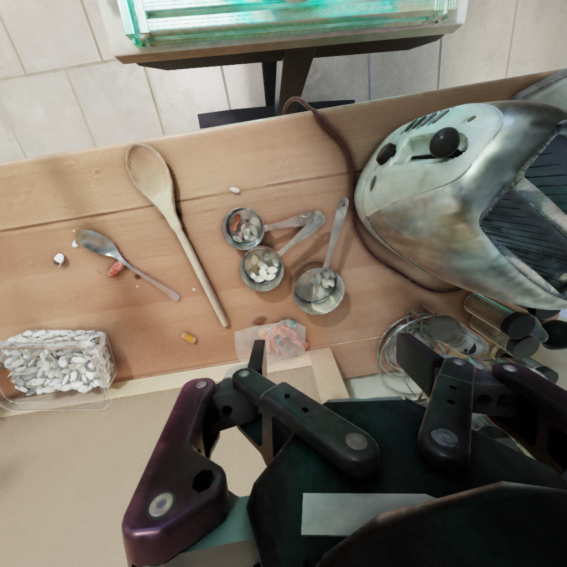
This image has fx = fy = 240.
The distance from the camera to the metal spoon at column 108, row 246 is 37cm.
The distance between the lens and the wooden spoon at column 138, row 157 is 32cm.
Along the camera's viewing axis, the measuring cup at column 257, row 257 is 39cm out.
From the lens, the spot at column 3, row 446 is about 37cm away.
The camera sees the spot at column 114, row 395 at a depth of 43cm.
A string stretched from the measuring cup at column 257, row 257 to the spot at column 114, row 395 would measure 37cm.
